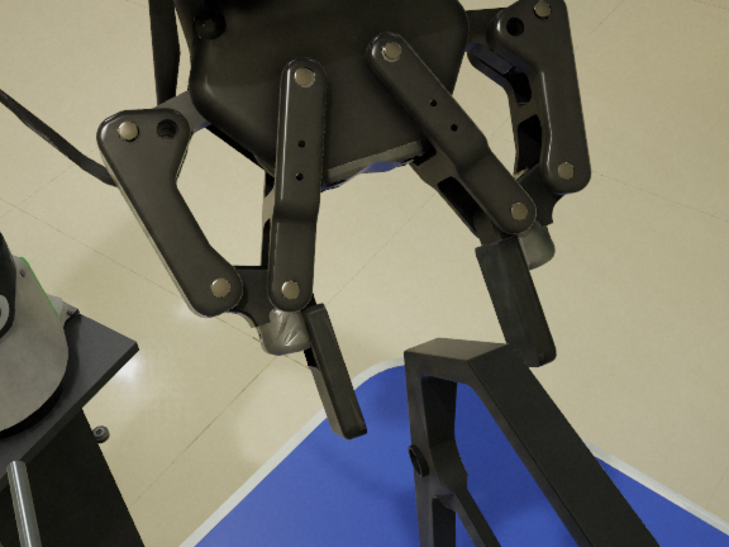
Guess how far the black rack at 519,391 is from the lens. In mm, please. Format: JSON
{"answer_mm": 205}

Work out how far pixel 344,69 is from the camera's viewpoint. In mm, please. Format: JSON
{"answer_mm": 267}

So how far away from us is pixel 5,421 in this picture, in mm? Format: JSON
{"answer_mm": 791}

